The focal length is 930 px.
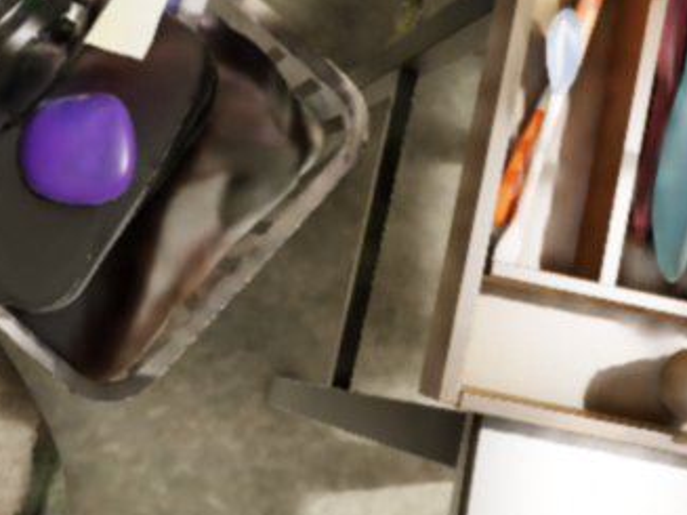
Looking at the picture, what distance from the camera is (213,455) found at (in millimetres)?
1166

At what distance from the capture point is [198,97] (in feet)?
2.582

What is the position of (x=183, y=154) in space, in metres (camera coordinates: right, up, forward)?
(-0.154, 0.099, 0.892)

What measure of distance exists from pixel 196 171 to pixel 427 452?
0.391 metres

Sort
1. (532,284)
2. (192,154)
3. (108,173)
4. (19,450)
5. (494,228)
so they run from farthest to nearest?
(19,450) > (192,154) > (108,173) > (494,228) > (532,284)

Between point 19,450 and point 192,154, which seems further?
point 19,450

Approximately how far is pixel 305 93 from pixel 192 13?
0.314m

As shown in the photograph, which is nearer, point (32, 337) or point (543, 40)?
point (543, 40)

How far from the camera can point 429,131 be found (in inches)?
48.17

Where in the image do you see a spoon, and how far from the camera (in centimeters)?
[570,49], 50.6 centimeters

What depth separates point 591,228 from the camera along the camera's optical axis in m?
0.505

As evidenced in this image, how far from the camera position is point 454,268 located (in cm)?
48.9

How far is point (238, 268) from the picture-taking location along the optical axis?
0.926 metres

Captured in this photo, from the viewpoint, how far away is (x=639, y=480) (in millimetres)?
524

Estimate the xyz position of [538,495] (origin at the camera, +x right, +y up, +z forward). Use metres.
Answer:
(0.106, -0.129, 0.513)

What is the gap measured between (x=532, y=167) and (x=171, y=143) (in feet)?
1.216

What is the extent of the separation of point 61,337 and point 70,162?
0.716ft

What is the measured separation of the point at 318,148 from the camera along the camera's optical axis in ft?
3.207
